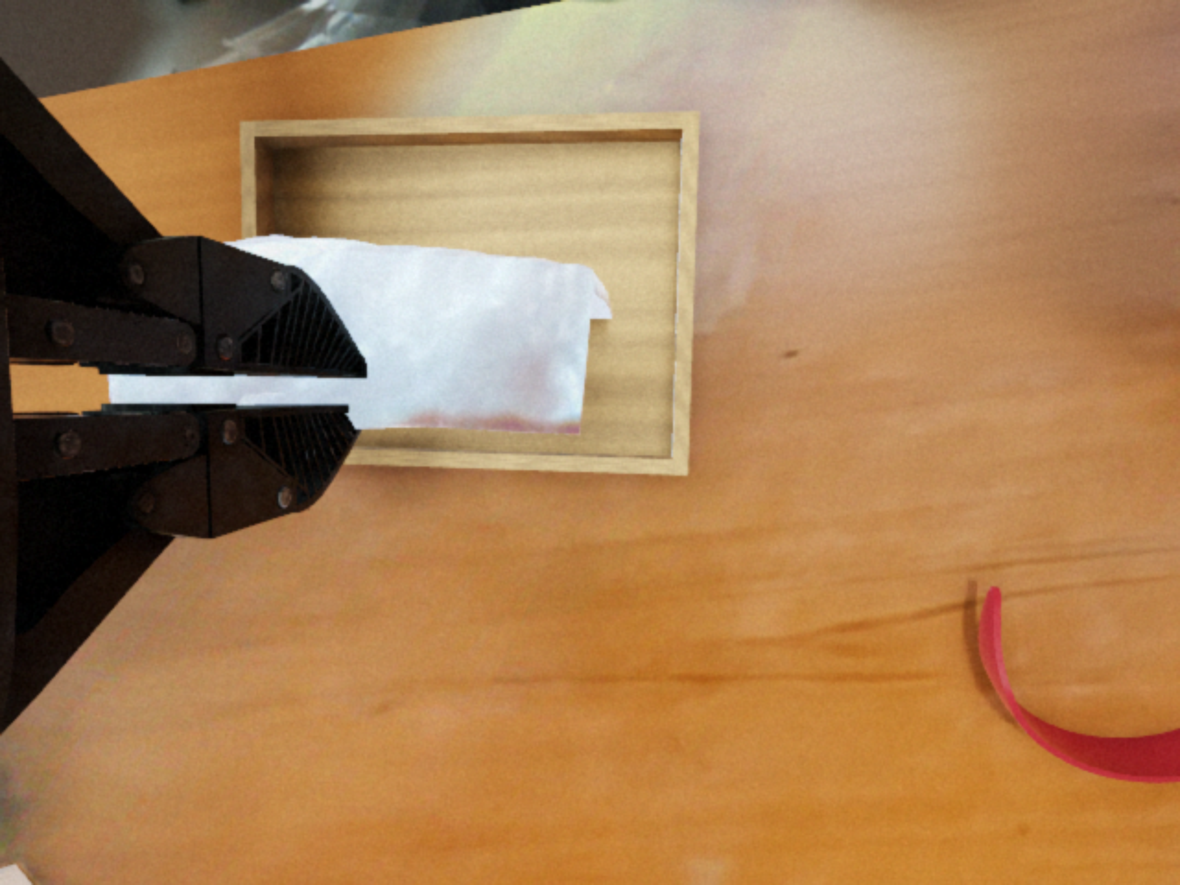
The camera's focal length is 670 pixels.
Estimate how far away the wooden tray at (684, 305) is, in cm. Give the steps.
Real size: about 18.0 cm
Opposite edges: (679, 475), (691, 112)
Apparent size = sqrt((691 - 679)^2 + (475 - 112)^2) = 363 px
Depth = focal length * real size / apparent size = 670 * 18.0 / 363 = 33.2 cm
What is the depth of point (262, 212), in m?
0.36
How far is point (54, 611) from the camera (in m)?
0.10
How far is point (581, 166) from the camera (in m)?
0.35
